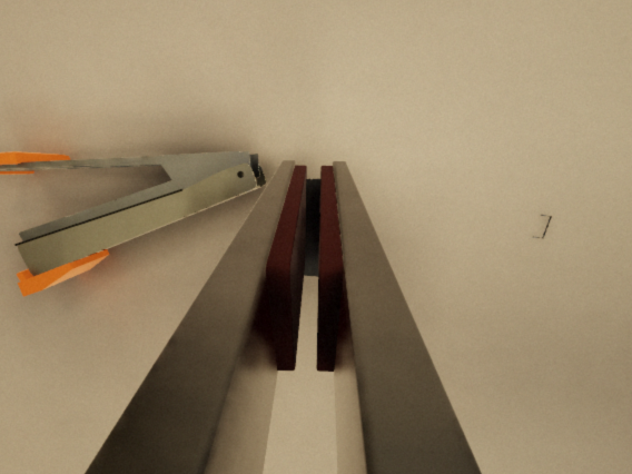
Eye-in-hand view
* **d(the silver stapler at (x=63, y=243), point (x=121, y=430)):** 10 centimeters
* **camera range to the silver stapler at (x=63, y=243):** 9 centimeters
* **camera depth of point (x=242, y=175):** 8 centimeters
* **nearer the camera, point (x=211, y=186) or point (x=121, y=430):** point (x=121, y=430)
